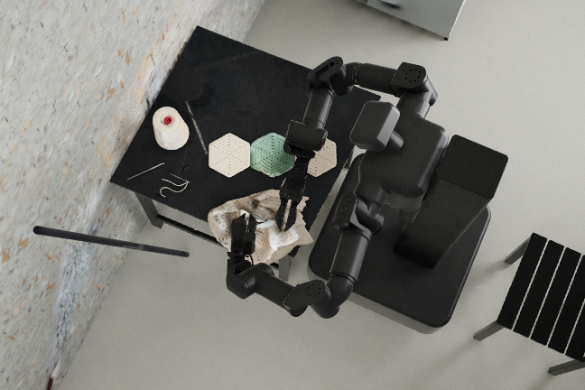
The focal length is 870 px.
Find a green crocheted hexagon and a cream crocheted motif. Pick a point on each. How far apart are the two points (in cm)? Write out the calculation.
Green crocheted hexagon: at (278, 162), depth ≈ 321.0 cm
Cream crocheted motif: at (230, 152), depth ≈ 322.6 cm
Gap across the image ≈ 18.1 cm
Depth gap = 322.6 - 321.0 = 1.6 cm
Total distance = sqrt(gap across the image^2 + depth gap^2) = sqrt(18.1^2 + 1.6^2) = 18.2 cm
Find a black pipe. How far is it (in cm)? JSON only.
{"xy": [137, 246], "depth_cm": 325.7}
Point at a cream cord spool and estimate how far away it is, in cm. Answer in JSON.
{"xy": [164, 122], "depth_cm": 308.5}
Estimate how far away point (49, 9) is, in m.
2.226
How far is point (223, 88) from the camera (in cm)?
330.5
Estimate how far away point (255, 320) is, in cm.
379.4
